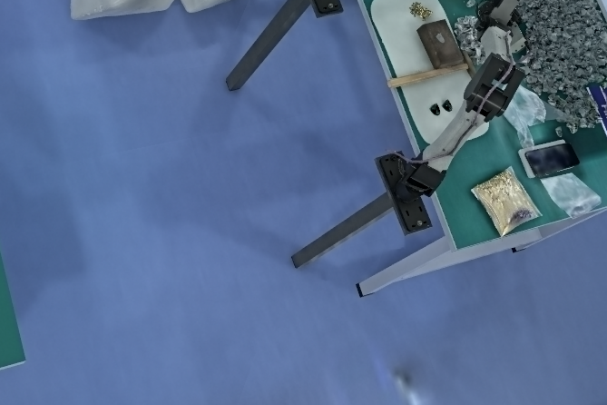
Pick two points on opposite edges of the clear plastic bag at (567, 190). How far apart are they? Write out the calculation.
True span ≈ 12.5 cm
Opposite edges: (554, 176), (588, 211)
Span in pixels = √((588 - 554)² + (211 - 176)²) = 49 px
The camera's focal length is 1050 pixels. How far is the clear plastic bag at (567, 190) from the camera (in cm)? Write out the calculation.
Depth = focal length × true span / span in pixels = 1050 × 12.5 / 49 = 267.9 cm
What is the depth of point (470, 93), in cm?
243.6
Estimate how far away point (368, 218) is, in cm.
283.4
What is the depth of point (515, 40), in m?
2.768
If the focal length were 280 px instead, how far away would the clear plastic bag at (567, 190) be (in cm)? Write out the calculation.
Depth = focal length × true span / span in pixels = 280 × 12.5 / 49 = 71.4 cm
